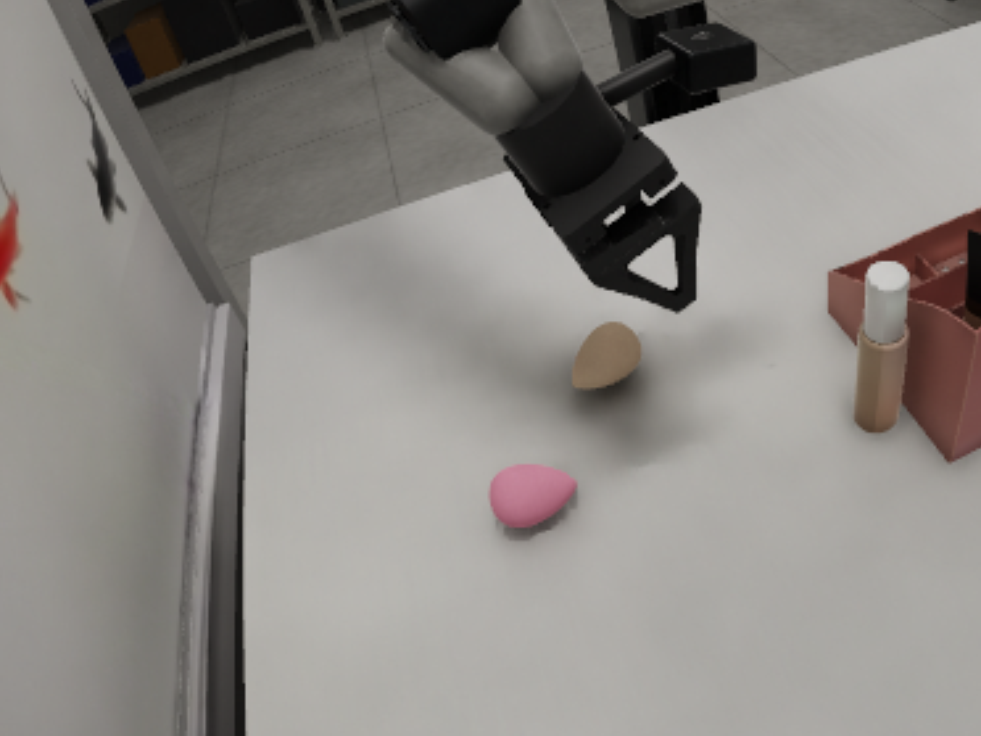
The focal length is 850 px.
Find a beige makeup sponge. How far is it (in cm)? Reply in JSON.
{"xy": [594, 357], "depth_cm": 56.7}
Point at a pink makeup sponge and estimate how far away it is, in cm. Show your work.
Location: (520, 505)
Endpoints: (488, 495), (572, 495)
Apparent span = 572 - 488 = 84 px
True span ≈ 5.1 cm
Distance from the camera = focal length · true span / apparent span = 850 · 5.1 / 84 = 51.6 cm
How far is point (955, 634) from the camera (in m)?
0.359
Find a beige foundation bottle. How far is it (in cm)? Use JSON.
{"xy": [884, 389], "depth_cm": 45.2}
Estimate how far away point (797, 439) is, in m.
0.497
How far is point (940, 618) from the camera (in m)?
0.370
